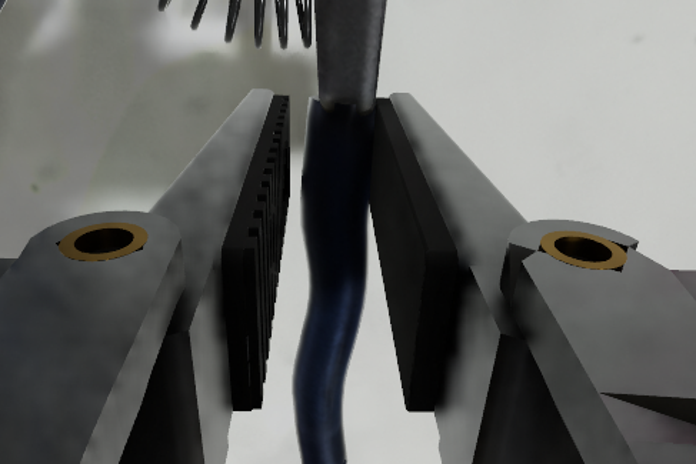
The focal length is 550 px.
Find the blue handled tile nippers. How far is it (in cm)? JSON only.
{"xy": [325, 327], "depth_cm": 12.0}
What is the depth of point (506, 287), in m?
0.04
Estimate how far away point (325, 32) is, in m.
0.09
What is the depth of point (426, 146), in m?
0.08
